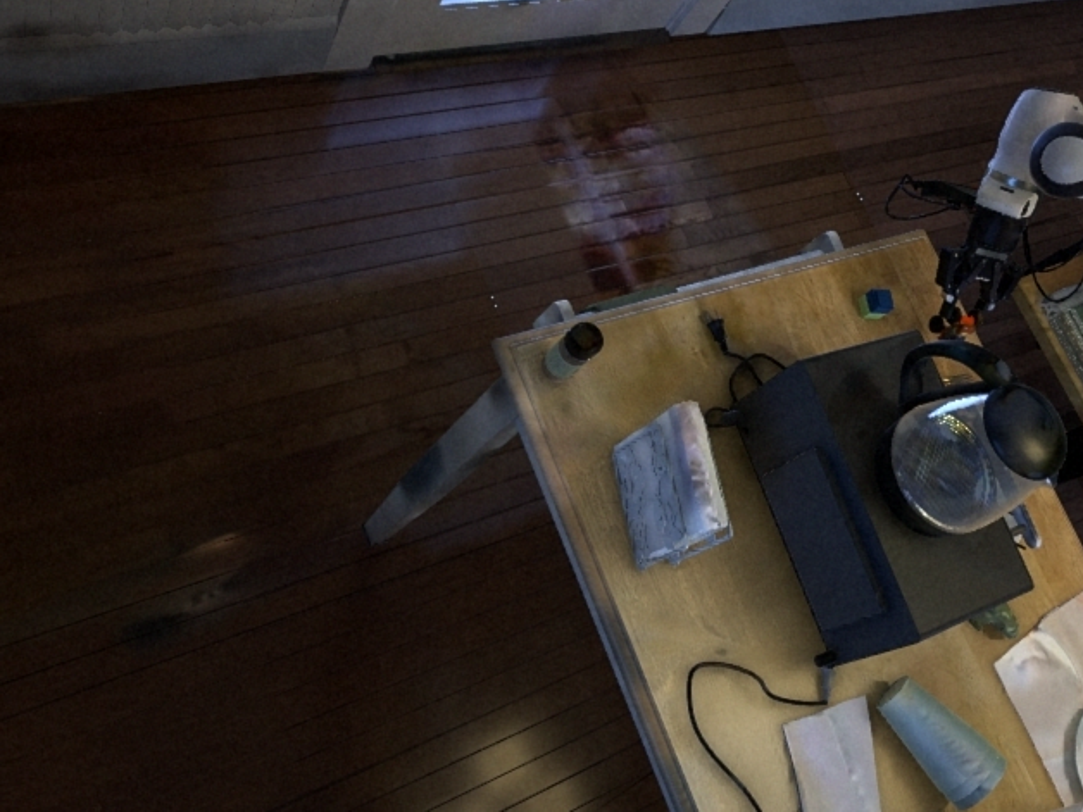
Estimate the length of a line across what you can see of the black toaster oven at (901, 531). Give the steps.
Physical size ≈ 35.5 cm
Endpoints: (831, 351), (940, 632)
Apparent size = √((940 - 831)² + (632 - 351)²) = 301 px
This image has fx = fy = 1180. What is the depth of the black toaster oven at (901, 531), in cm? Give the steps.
Depth = focal length · physical size / apparent size = 1180 · 35.5 / 301 = 139.2 cm
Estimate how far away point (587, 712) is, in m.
2.303
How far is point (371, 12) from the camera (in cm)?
247.1
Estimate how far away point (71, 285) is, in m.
2.193
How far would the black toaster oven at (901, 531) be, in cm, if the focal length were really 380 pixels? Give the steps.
Depth = focal length · physical size / apparent size = 380 · 35.5 / 301 = 44.8 cm
